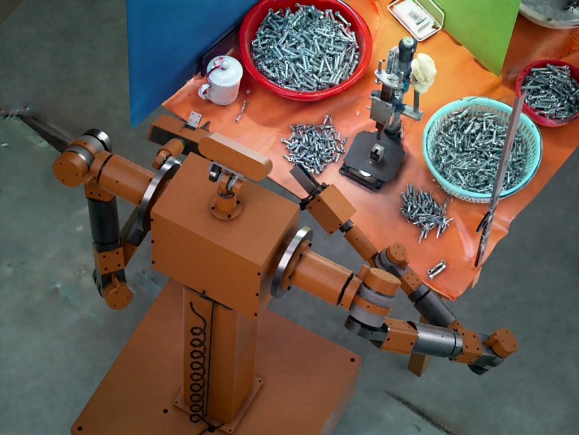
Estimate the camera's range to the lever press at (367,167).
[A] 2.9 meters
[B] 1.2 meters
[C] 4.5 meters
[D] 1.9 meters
[C] 4.5 meters
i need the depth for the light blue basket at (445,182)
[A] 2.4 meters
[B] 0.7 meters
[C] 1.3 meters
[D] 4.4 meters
[D] 4.4 meters
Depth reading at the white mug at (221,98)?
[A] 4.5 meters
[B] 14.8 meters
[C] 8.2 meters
[A] 4.5 meters
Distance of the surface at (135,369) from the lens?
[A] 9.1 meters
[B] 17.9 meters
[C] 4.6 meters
[C] 4.6 meters
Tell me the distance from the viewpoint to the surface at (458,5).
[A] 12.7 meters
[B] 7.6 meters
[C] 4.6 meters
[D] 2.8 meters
[C] 4.6 meters
